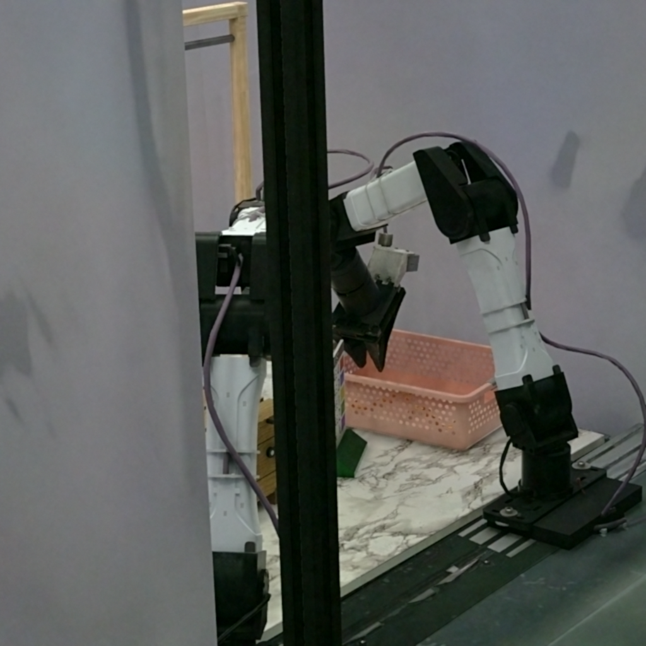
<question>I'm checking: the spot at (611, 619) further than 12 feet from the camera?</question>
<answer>no</answer>
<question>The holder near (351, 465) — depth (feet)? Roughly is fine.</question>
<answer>Maybe 8 feet.</answer>
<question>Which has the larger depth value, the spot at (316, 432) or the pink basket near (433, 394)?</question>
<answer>The pink basket near (433, 394) is the farther one.</answer>
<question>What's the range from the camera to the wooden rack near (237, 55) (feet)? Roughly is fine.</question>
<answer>Roughly 8 feet.</answer>
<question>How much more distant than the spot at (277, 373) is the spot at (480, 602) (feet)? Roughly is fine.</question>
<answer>3 feet more distance.</answer>
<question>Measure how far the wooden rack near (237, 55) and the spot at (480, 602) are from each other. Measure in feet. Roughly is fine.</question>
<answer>Best guess: 3 feet.</answer>
